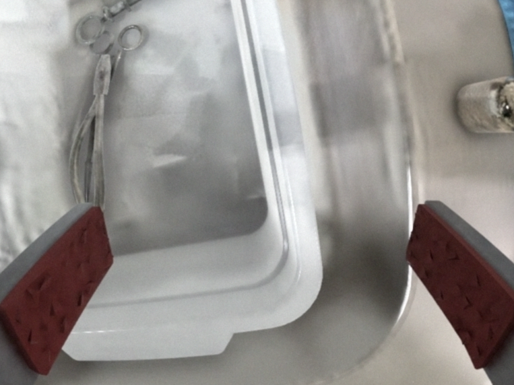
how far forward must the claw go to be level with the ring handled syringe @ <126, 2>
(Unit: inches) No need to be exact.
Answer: approximately 8 inches
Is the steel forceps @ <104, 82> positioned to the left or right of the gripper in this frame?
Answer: left
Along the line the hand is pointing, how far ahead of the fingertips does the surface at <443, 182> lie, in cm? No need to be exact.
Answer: approximately 5 centimeters
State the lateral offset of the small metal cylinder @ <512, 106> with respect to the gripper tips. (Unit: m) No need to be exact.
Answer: right 0.09 meters
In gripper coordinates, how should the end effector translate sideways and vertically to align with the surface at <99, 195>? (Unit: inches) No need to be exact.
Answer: left 5 inches, then down 2 inches
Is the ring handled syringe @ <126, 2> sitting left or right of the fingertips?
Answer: left
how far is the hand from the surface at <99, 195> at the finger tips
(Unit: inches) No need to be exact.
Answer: approximately 8 inches
